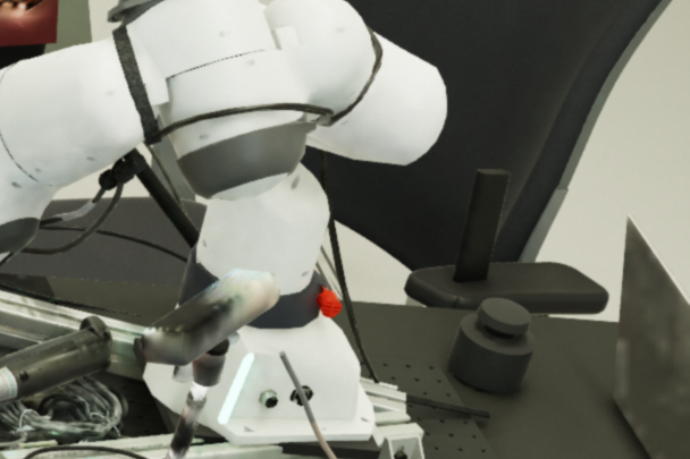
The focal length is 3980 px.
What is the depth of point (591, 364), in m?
4.126
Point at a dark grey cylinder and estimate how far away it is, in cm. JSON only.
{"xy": [498, 354], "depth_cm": 399.0}
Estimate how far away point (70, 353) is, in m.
3.729
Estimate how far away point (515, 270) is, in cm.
434.8
